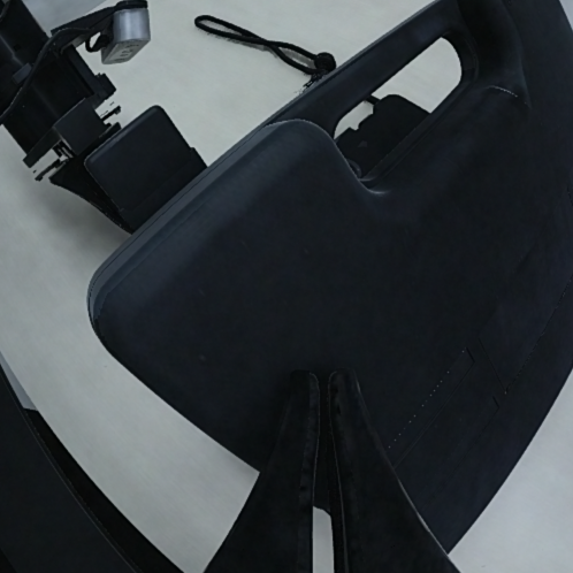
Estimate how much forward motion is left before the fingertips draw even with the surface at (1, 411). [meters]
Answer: 0.050 meters
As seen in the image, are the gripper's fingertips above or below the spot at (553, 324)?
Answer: below
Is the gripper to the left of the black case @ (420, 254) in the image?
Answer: yes
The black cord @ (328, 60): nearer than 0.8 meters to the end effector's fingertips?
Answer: yes
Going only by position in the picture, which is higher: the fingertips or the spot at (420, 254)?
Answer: the spot at (420, 254)
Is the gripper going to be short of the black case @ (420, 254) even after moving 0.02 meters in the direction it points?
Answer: yes
